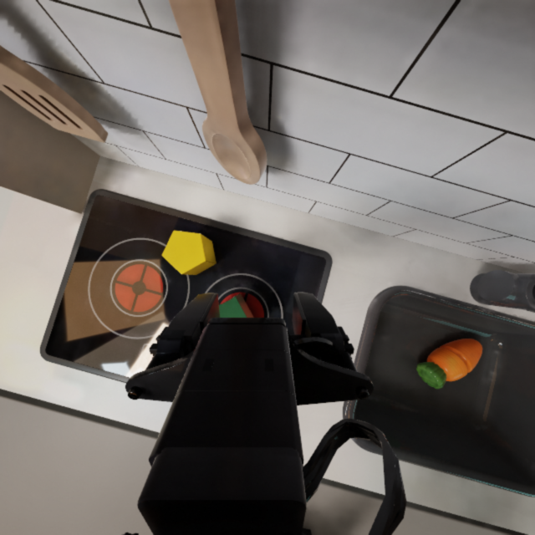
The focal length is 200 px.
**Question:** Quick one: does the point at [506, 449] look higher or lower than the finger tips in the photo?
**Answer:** The point at [506, 449] is lower in the photo.

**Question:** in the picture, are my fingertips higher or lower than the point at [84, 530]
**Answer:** The fingertips are higher in the picture.

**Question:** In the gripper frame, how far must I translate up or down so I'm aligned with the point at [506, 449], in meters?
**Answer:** In the end effector's frame, the vertical correction needed to align with the point at [506, 449] is 0.221 m down.

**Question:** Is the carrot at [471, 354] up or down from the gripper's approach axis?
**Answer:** To aim directly at the carrot at [471, 354], the end effector must shift, in its own frame, down.

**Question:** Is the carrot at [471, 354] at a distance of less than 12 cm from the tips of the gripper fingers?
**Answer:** No

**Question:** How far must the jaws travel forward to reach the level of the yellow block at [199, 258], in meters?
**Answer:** Still 0.048 m.

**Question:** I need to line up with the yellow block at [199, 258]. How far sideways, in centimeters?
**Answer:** About 5.3 cm left.

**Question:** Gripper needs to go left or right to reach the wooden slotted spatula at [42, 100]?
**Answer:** My answer: left.

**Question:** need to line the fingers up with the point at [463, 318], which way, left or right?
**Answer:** Right, that's it.

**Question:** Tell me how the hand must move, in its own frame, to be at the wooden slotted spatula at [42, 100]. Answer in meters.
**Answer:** You'd move 0.115 m left, 0.119 m up and 0.017 m forward.

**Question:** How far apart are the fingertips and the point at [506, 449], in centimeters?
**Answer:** Looks like 37.1 cm.

